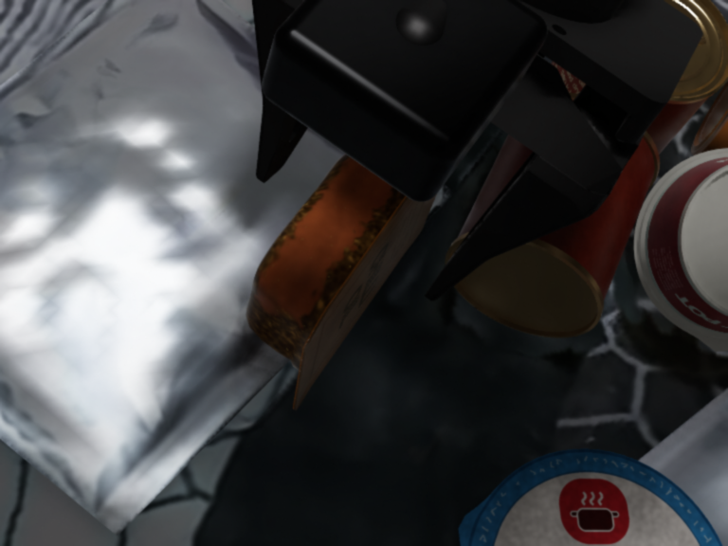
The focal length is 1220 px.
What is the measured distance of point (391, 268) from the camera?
413 mm

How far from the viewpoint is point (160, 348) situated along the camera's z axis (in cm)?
37.6

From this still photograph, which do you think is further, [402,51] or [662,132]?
[662,132]

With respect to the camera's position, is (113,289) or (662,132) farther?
(662,132)

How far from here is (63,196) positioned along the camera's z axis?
1.265 ft

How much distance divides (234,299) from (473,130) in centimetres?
17.4

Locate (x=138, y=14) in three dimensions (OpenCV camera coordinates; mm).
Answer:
(-80, -92, 434)

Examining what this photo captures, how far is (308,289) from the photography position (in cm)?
35.2

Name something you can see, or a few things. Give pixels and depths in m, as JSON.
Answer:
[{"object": "orange-brown block", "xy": [359, 223], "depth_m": 0.363}]

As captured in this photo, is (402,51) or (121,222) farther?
(121,222)

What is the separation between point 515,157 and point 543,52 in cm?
11.4

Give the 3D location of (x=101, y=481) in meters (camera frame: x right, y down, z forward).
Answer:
(-0.077, 0.061, 0.361)

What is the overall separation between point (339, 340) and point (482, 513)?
0.083 meters

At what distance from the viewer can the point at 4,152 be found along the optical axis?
1.287 ft

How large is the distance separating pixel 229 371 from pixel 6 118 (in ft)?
0.369

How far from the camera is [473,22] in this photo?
0.238m

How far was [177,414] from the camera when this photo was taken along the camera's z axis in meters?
0.374

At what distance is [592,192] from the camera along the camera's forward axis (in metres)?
0.301
